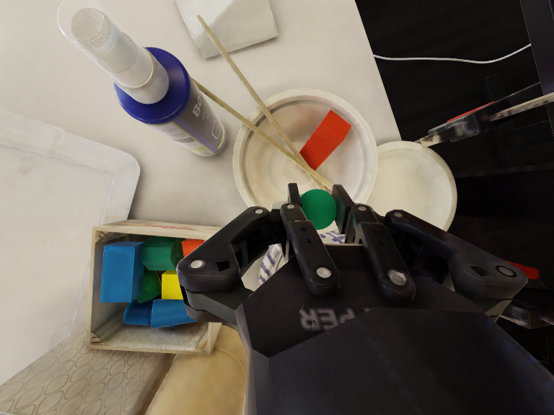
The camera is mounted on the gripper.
Does the wooden chopsticks at (204, 25) or the chopstick at (284, 150) sit farther from the camera? Answer: The chopstick.
How much distance separates the camera from the long blue block at (121, 266)? A rough figure will do. Answer: 23 cm.
Is the blue spray bottle at (200, 130) more in the foreground than the point at (182, 339)? Answer yes or no. Answer: Yes.
